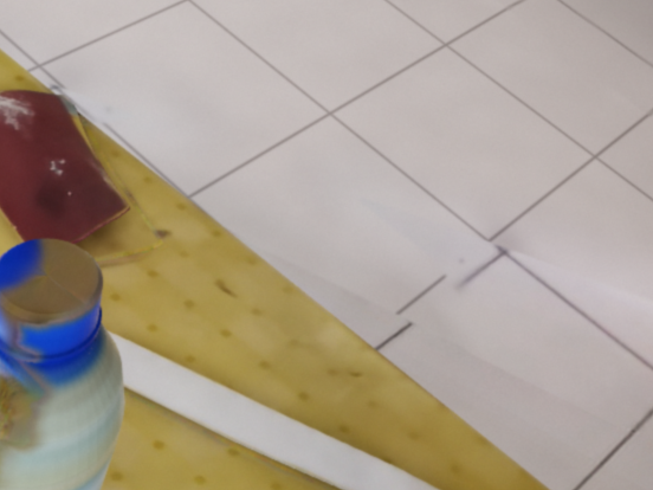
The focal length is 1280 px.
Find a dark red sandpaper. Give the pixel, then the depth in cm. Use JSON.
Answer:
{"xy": [13, 155], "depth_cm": 66.6}

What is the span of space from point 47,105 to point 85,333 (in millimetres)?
344

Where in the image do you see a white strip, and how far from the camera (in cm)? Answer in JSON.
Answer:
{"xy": [251, 429], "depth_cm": 59.2}

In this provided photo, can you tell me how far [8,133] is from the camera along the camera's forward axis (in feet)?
2.211

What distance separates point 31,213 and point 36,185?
1.6cm

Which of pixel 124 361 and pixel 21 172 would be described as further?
pixel 21 172

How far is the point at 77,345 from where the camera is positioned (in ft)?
1.269

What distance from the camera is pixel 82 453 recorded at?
0.408 m

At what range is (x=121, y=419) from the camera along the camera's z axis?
42.7 centimetres

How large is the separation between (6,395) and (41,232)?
0.870 feet

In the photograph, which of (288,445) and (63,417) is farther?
(288,445)

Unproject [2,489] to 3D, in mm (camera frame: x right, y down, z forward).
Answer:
(-102, 77, 404)

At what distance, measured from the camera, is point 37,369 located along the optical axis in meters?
0.388

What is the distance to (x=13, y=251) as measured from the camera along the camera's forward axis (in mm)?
385

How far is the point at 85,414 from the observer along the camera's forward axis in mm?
401

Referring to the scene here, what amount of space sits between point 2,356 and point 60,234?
0.260m

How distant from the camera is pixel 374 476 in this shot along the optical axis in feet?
1.929

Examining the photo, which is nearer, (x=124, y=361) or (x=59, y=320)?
(x=59, y=320)

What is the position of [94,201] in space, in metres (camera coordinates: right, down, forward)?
(-0.117, -0.022, 0.648)
